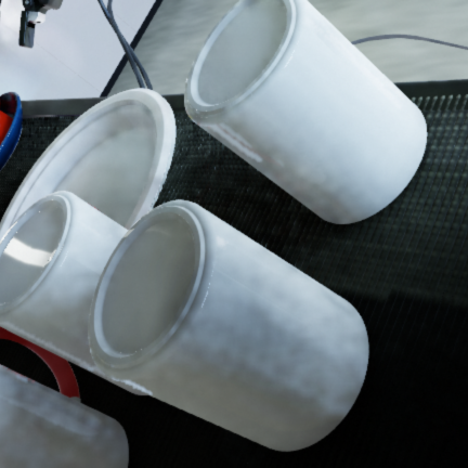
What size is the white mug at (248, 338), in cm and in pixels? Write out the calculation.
Actual size ≈ 12.8 cm
Edge pixels: (105, 266), (358, 393)
Apparent size = √((358 − 105)² + (393 − 266)²) = 283 px
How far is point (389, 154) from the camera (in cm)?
40.3
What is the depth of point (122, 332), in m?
0.333
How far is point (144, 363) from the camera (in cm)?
31.2
